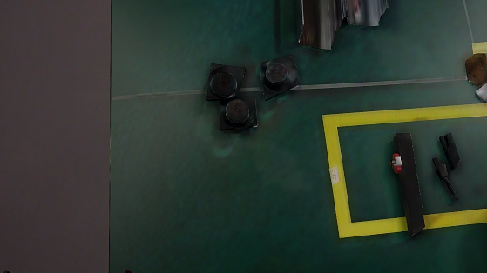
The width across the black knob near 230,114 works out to 0.06 m.
